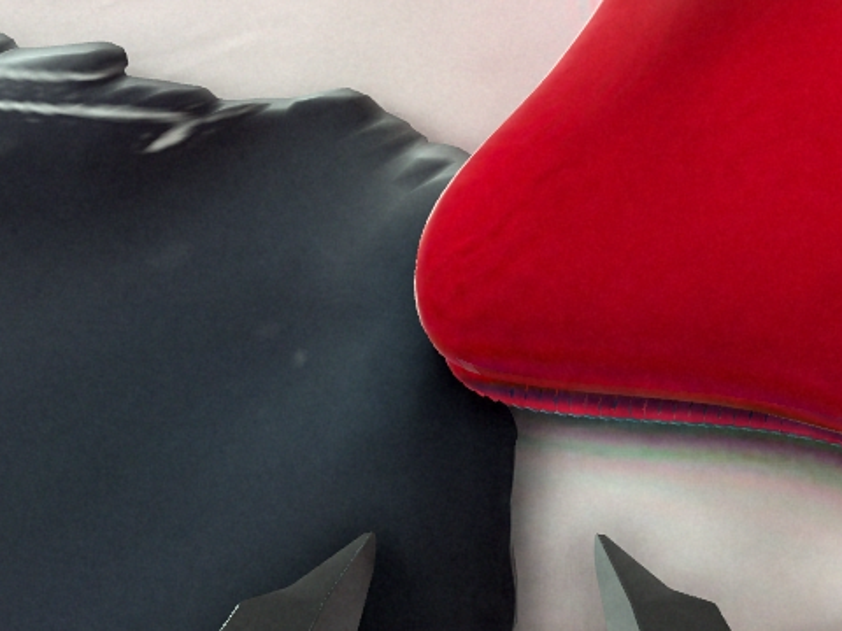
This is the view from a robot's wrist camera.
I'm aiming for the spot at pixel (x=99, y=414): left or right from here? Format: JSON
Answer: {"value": "left"}
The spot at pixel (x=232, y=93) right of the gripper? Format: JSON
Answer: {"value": false}
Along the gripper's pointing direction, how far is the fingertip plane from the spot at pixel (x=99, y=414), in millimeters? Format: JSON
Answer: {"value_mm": 25}
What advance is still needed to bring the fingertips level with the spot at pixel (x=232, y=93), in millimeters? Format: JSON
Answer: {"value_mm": 114}
